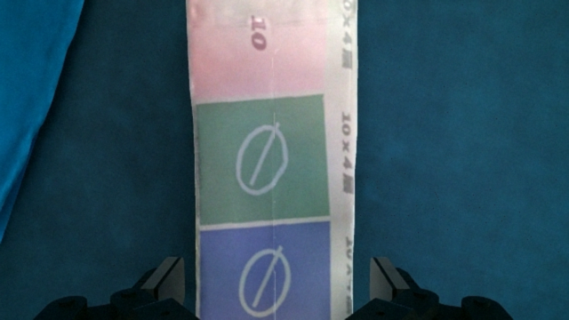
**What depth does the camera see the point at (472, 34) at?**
21.7 centimeters.

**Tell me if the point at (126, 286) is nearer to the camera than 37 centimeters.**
Yep.

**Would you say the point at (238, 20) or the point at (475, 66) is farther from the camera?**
The point at (475, 66).

